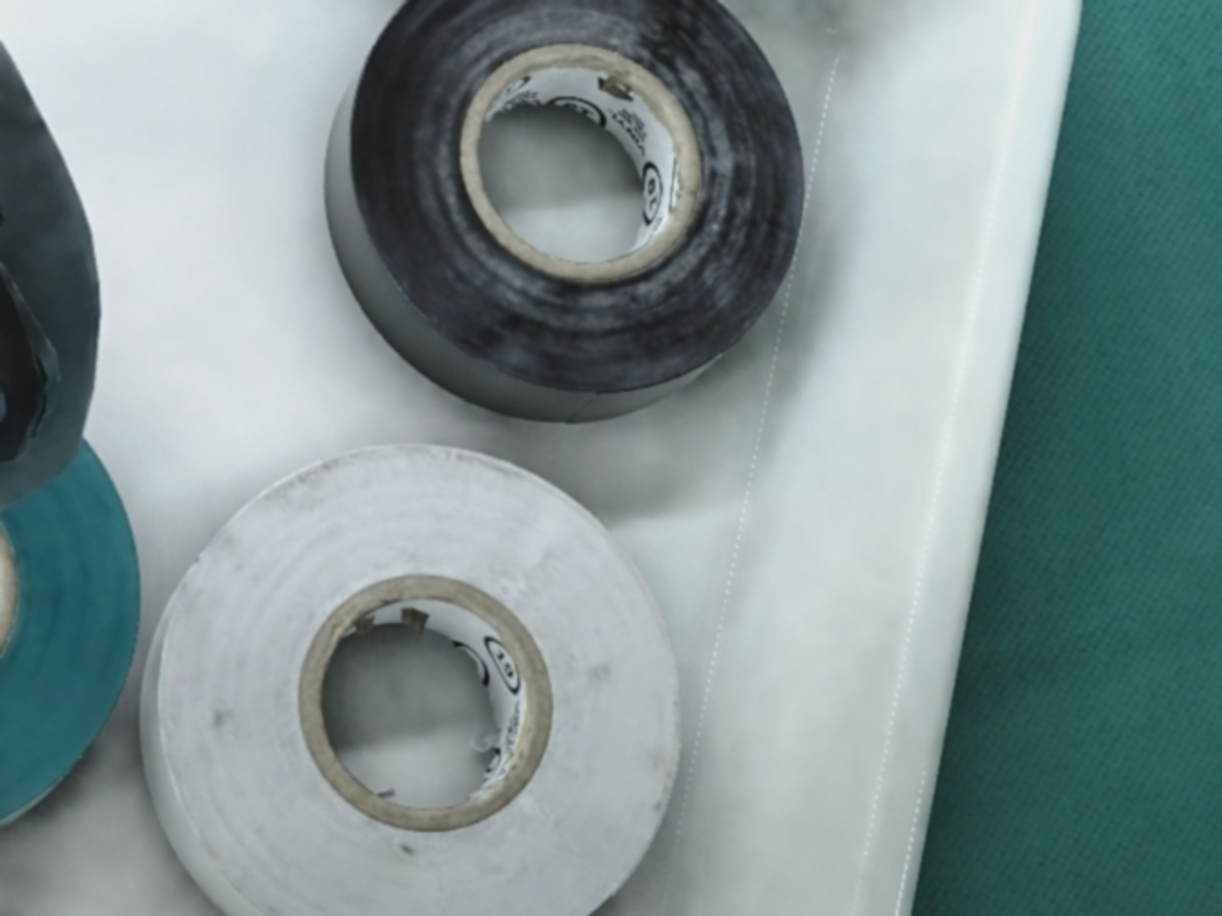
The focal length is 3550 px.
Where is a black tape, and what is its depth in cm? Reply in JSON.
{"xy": [396, 132], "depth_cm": 52.3}
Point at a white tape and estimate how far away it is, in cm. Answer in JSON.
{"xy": [456, 884], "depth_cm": 50.2}
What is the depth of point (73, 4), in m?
0.534
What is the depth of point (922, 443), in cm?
51.8
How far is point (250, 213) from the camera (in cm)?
53.4
